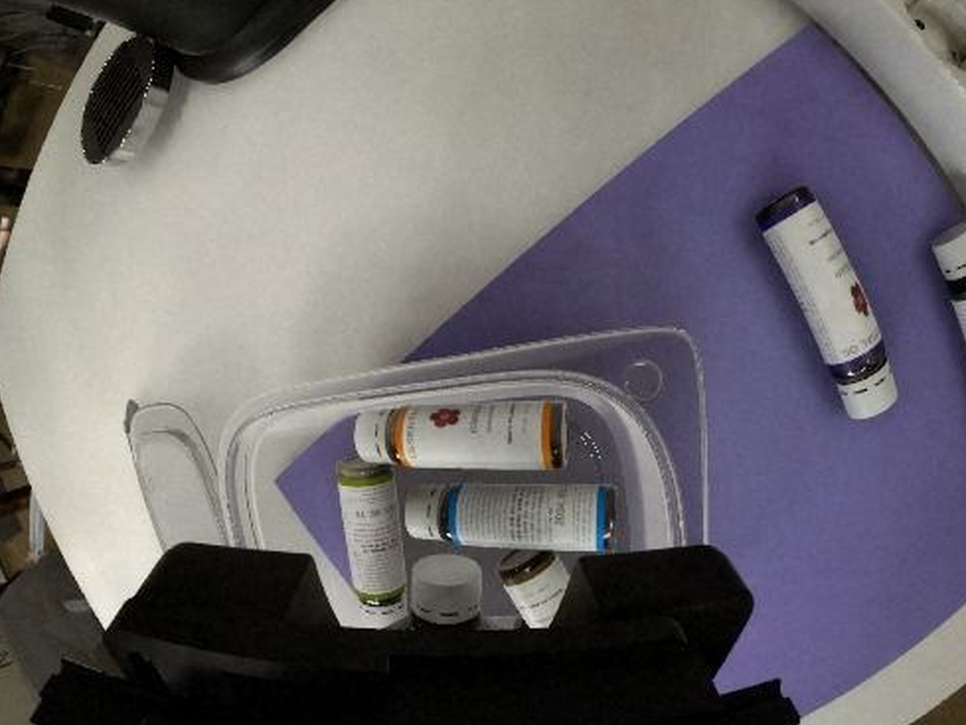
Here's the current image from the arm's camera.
Given the gripper's current pointing direction, how far ahead of the fingertips is the white bottle @ (824, 265), in centimetres?
Approximately 0.7 centimetres.
Estimate how far the white bottle @ (824, 265) sits to the left or right of the gripper tips. Give it in centimetres.
Close to 11.7 centimetres right.
In camera terms, does the TCP go up or down to point at the white bottle @ (824, 265)?
Up, as the camera sees it.
